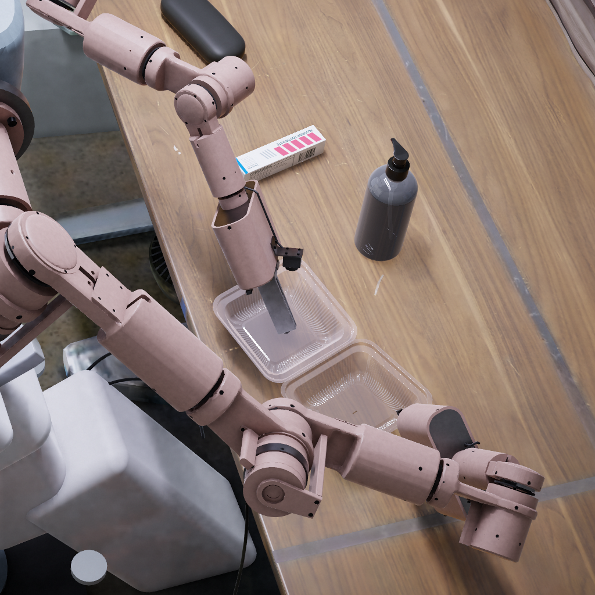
Say how far the surface at (418, 200) is from the dispenser bottle at (373, 223). [feet] -> 0.5ft.
Which one is closer to the lens, the surface at (414, 443) or the dispenser bottle at (373, 223), in this image? -> The surface at (414, 443).
Guess how far the surface at (328, 423) is from the lens. [feet] -> 6.9ft.
Estimate the camera's range to the surface at (585, 316). [feet] -> 8.8ft.
Between the surface at (414, 443) and the surface at (520, 453), how far is it (feet)? -> 1.4ft.
what is distance of the surface at (418, 200) to the camera
[feet] -> 9.1ft.
What distance separates the surface at (74, 204) from the camera (feet)? -> 12.5ft.
